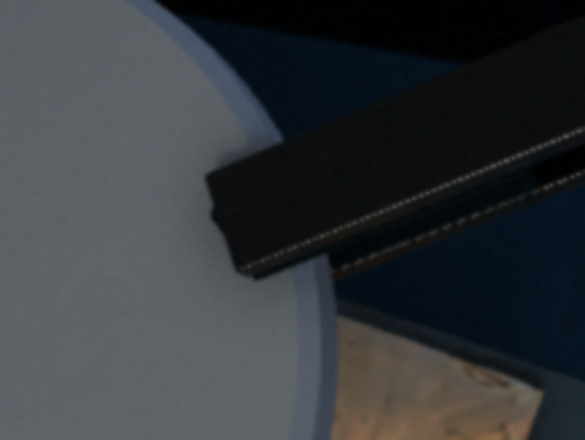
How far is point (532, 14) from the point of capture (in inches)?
46.09

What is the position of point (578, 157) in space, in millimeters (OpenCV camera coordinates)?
(53, -12, 319)

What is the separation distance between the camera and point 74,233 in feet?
1.065

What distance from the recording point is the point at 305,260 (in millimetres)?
310

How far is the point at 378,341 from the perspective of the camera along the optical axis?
0.440 metres

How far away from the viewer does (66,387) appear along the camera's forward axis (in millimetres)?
320

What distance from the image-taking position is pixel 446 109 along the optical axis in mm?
298

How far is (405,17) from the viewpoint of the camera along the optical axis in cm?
116.8

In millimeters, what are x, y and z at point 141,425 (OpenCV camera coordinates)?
(-27, 37, 314)

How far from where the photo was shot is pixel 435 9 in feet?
3.838

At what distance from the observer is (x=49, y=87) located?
0.331m
